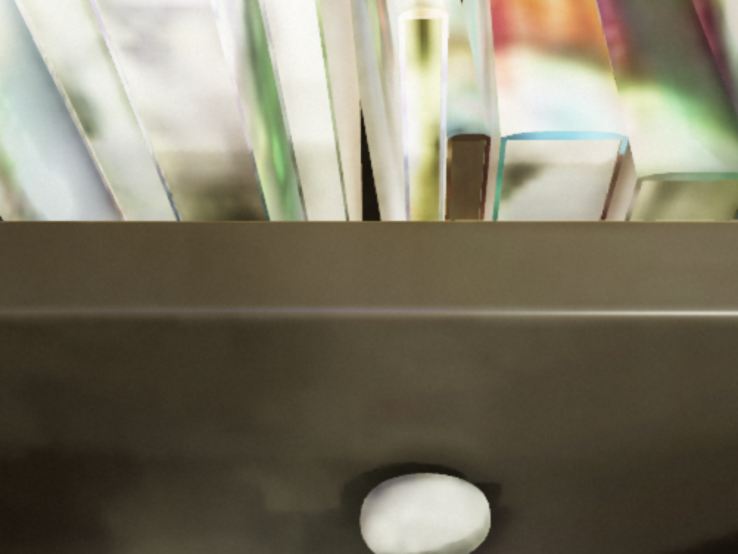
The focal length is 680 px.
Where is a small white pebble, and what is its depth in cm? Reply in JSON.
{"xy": [445, 512], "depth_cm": 10.1}
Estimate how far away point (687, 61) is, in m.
0.179
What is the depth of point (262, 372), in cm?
8.8
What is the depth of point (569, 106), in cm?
16.4
